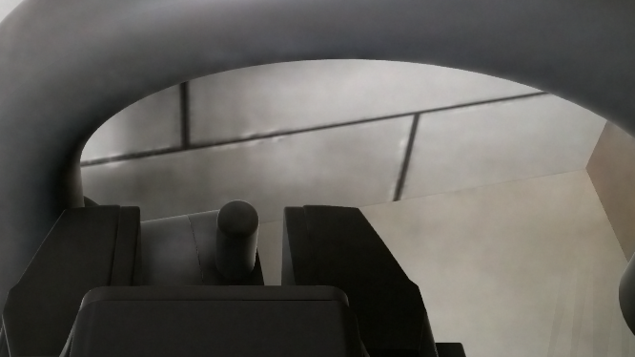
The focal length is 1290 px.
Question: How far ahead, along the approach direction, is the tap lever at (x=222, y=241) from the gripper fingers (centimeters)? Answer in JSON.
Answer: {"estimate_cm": 1.8}

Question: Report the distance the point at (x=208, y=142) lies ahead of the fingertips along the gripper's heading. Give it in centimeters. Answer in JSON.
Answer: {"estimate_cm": 5.7}

